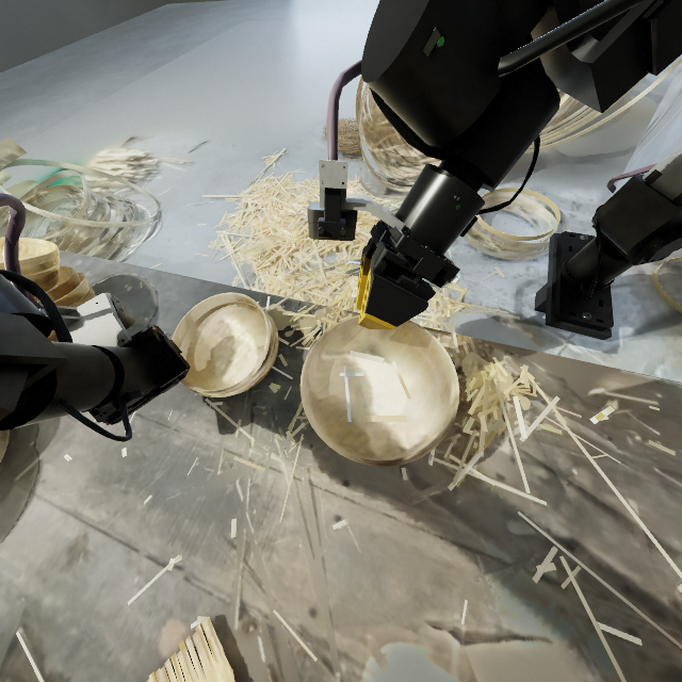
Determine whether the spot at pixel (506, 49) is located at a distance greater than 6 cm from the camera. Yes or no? Yes
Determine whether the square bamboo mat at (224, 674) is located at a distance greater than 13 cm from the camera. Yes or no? Yes
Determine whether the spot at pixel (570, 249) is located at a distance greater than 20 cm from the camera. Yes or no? Yes
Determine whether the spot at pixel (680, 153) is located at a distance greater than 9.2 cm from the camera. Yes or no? Yes
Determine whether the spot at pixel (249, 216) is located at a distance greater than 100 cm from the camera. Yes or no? No
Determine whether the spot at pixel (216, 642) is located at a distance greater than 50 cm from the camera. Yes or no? No
